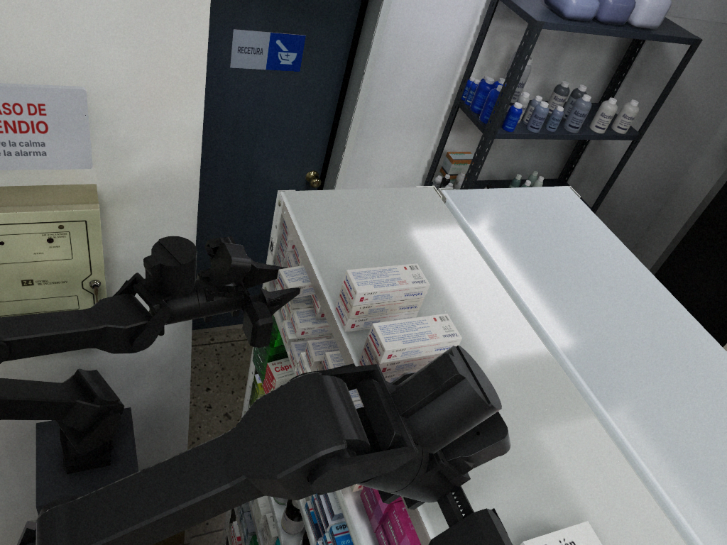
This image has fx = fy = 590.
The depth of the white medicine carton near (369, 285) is 77 cm.
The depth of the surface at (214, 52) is 223 cm.
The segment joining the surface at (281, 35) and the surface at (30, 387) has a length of 187 cm.
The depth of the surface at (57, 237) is 115 cm.
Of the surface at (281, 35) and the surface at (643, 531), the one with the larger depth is the surface at (281, 35).
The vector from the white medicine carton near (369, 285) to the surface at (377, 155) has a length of 201 cm.
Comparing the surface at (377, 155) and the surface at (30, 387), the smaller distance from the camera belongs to the surface at (30, 387).
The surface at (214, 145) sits 251 cm from the camera.
